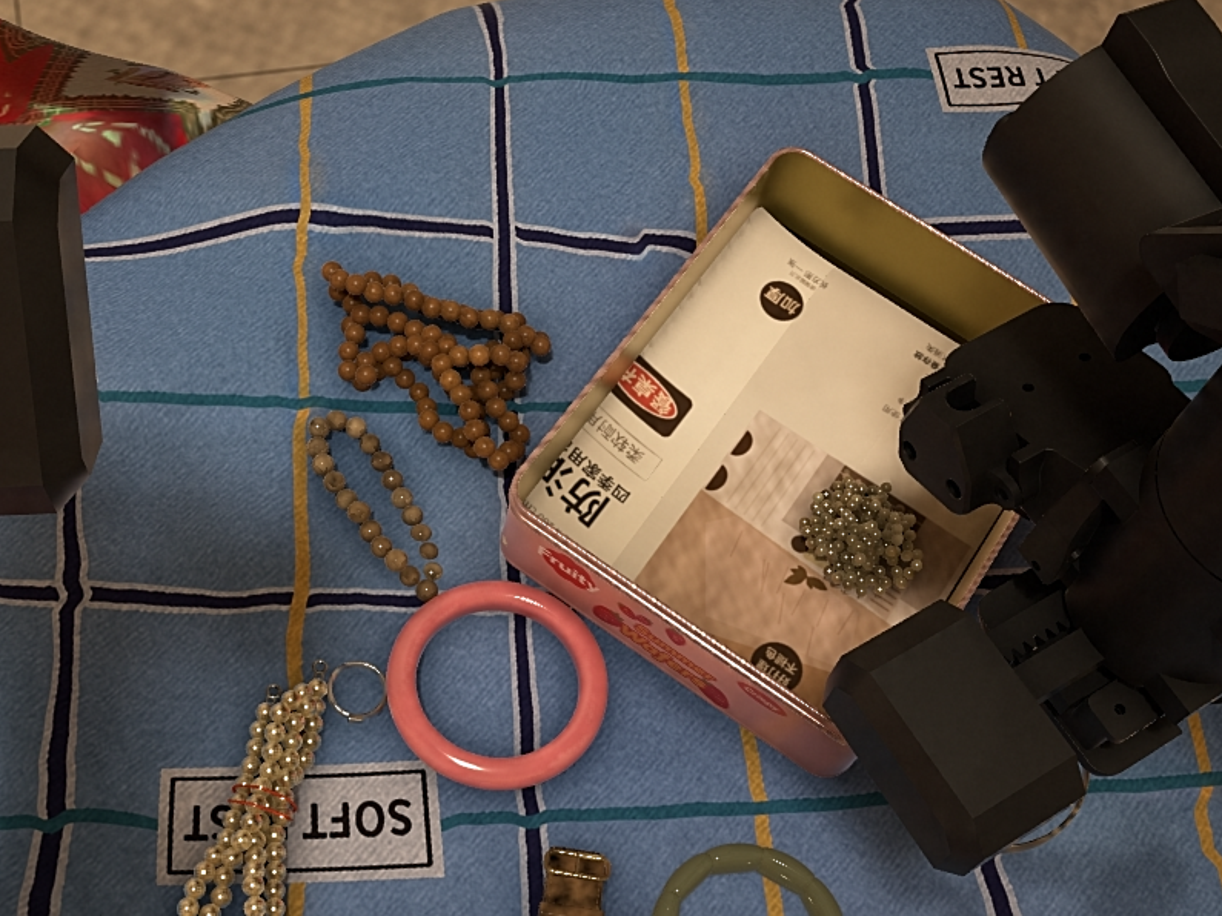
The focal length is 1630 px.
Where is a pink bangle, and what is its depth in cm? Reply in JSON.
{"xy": [409, 641], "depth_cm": 57.9}
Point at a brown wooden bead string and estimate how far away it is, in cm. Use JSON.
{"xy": [434, 346], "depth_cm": 61.6}
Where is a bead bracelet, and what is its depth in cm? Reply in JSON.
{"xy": [378, 464], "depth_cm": 61.3}
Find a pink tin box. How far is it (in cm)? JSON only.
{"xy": [812, 192], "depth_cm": 66.4}
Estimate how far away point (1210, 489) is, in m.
0.361
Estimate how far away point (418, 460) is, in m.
0.624
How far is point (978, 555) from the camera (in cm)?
62.0
